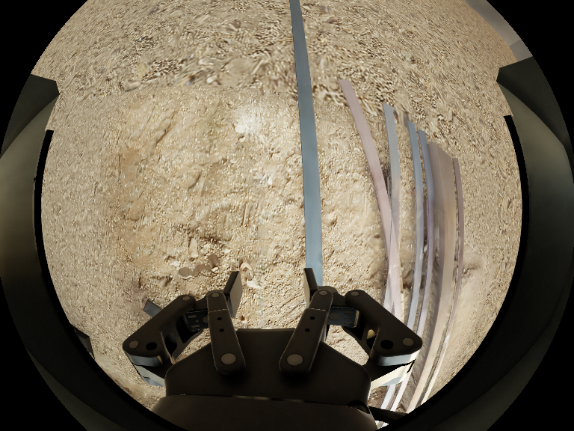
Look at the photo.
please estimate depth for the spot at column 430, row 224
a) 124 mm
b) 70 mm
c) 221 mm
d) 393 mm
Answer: d
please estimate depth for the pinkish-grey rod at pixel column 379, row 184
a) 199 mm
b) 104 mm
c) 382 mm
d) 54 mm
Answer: c
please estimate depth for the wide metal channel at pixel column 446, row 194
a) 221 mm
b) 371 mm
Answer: b
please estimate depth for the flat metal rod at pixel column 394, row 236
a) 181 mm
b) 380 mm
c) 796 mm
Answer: b
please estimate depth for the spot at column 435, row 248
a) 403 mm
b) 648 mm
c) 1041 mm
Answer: a
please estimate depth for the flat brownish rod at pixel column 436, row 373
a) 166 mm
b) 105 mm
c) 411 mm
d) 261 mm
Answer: c
